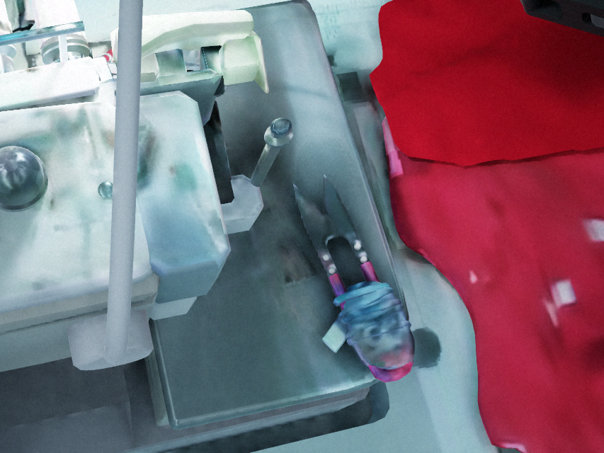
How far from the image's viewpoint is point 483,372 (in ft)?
2.037

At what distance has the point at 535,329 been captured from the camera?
0.617 metres

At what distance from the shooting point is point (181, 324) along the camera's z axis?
513 mm

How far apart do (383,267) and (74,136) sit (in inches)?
7.86

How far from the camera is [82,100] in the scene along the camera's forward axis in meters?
0.424

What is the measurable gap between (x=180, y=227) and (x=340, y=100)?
18.7 centimetres

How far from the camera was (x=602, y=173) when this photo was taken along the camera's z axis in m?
0.655

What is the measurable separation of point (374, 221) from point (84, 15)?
24.6 centimetres

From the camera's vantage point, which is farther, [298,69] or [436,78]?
[436,78]

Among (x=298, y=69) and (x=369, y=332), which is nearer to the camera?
(x=369, y=332)

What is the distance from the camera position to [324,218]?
1.764ft

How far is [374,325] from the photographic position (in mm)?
514

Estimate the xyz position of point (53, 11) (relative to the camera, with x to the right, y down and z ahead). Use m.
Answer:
(-0.110, -0.095, 0.442)

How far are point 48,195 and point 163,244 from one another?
5.0 centimetres

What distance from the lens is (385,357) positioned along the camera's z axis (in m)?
0.510

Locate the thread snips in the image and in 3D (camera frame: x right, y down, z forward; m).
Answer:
(390,344), at (0.045, 0.060, 0.512)

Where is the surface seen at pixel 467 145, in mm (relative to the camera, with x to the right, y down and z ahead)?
(107, -53, 647)
